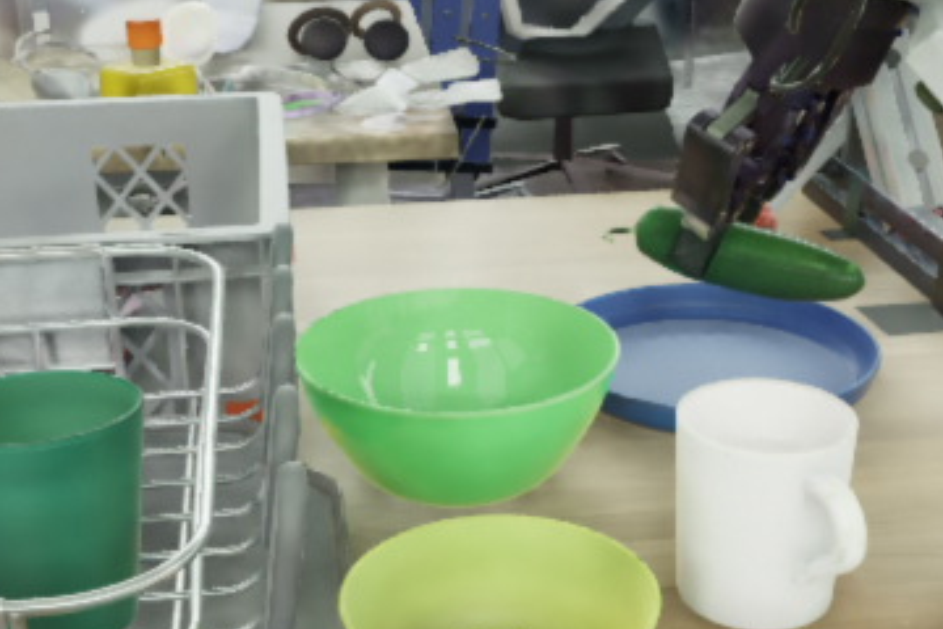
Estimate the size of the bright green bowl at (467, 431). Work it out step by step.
Real size ≈ 13.7 cm
Edge pixels: (306, 398), (604, 398)
Size in the image = 604 − 306 = 298 px
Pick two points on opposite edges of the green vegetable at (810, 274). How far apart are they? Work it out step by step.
Real size ≈ 7.8 cm
Edge pixels: (717, 251), (863, 288)
Size in the image = √((863 − 717)² + (288 − 251)²) = 151 px
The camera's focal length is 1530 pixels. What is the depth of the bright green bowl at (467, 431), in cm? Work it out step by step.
Distance from the camera = focal length × real size ÷ size in the image = 1530 × 13.7 ÷ 298 = 70.3 cm
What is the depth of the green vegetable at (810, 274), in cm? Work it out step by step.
Distance from the camera = focal length × real size ÷ size in the image = 1530 × 7.8 ÷ 151 = 79.0 cm
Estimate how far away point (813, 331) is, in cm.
90.8
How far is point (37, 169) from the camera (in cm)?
99.6
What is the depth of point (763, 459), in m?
0.592
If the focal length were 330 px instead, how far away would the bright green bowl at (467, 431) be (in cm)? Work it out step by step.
Distance from the camera = focal length × real size ÷ size in the image = 330 × 13.7 ÷ 298 = 15.2 cm
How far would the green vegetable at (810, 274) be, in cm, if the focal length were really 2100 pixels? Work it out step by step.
Distance from the camera = focal length × real size ÷ size in the image = 2100 × 7.8 ÷ 151 = 108.5 cm
